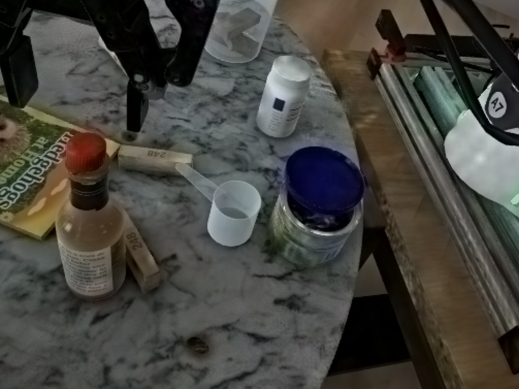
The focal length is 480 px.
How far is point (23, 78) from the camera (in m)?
0.261
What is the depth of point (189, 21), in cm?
22.0
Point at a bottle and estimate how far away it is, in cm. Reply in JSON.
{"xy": [97, 272], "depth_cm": 37.7}
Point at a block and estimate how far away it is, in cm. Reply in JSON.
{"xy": [168, 163], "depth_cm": 50.8}
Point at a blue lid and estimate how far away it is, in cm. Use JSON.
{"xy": [305, 179], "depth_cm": 48.8}
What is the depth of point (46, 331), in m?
0.386
